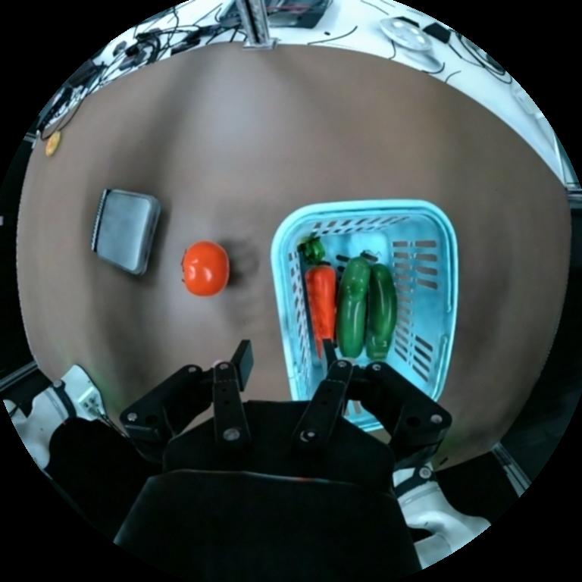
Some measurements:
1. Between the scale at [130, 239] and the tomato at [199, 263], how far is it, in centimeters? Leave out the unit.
18.8
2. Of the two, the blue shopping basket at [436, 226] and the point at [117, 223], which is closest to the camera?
blue shopping basket at [436, 226]
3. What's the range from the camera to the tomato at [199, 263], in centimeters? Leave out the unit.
25.5
